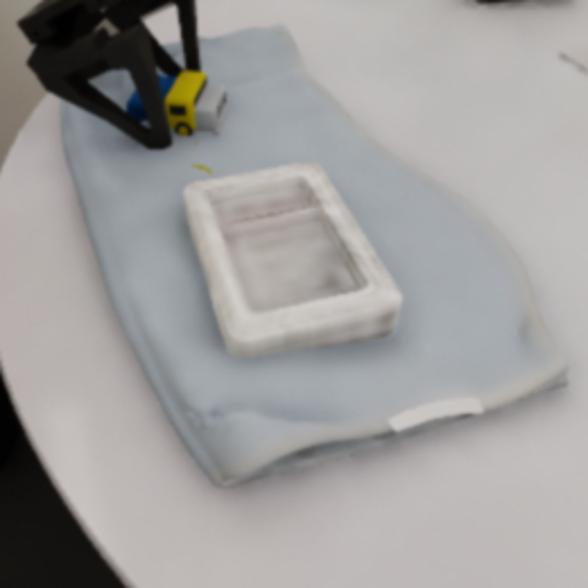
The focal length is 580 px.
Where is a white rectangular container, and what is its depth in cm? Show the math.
Pixel: (286, 215)
Edge pixels: (205, 276), (370, 245)
Size in pixels = √((370 − 205)² + (276 − 245)²) = 168 px
True size ≈ 7.7 cm
Depth = focal length × true size ÷ size in pixels = 580 × 7.7 ÷ 168 = 26.6 cm
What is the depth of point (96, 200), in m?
0.33
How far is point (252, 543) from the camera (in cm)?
20.9
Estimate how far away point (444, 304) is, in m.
0.27
